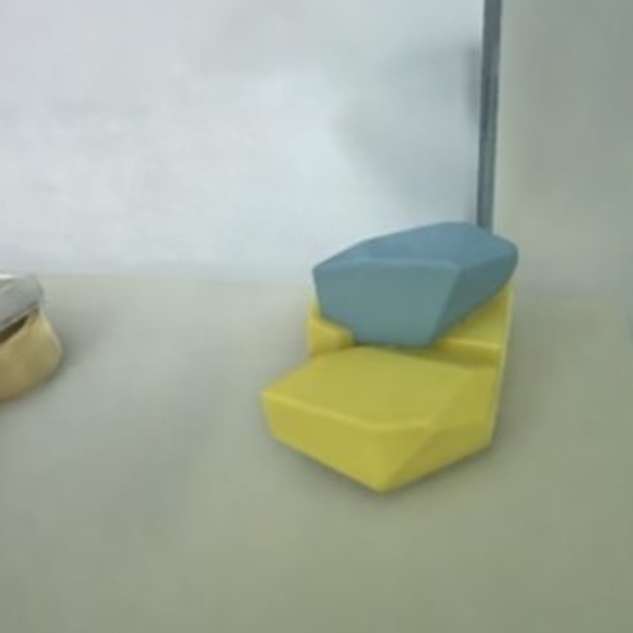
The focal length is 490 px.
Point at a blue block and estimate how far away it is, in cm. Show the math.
Location: (369, 298)
Edges: (319, 309), (516, 265)
Size in pixels = sqrt((516 - 319)^2 + (309 - 265)^2) = 202 px
Actual size: about 12.5 cm
Depth = focal length * actual size / size in pixels = 490 * 12.5 / 202 = 30.3 cm
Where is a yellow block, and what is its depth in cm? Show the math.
Location: (402, 433)
Edges: (266, 418), (494, 418)
Size in pixels = 494 - 266 = 228 px
Actual size: about 13.0 cm
Depth = focal length * actual size / size in pixels = 490 * 13.0 / 228 = 27.9 cm
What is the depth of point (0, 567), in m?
0.30
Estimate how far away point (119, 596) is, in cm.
27.6
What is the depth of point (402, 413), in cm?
26.0
